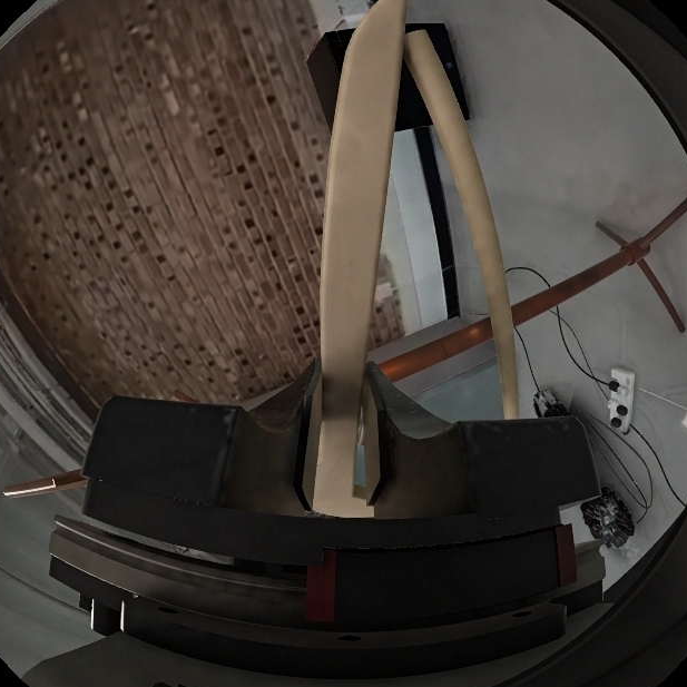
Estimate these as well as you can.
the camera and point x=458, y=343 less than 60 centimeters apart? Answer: yep
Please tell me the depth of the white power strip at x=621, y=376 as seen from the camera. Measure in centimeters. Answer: about 73.1 centimeters
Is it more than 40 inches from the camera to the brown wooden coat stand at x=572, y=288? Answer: nope
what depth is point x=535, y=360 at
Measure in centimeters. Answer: about 126.3 centimeters
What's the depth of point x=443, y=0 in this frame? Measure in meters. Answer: about 0.626 meters
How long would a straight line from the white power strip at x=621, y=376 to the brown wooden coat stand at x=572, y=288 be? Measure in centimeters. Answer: about 60.7 centimeters
